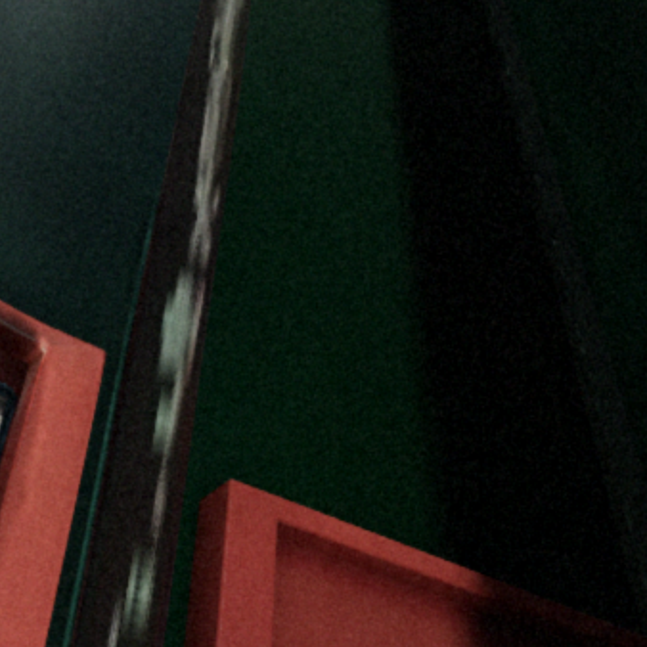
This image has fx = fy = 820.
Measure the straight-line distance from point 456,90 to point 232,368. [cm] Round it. 51 centimeters
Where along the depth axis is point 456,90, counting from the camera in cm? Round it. 86 centimeters
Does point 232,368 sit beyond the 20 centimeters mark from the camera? yes
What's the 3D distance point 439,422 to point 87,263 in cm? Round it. 25 centimeters
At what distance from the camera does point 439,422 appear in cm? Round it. 55 centimeters
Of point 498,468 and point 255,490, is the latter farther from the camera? no
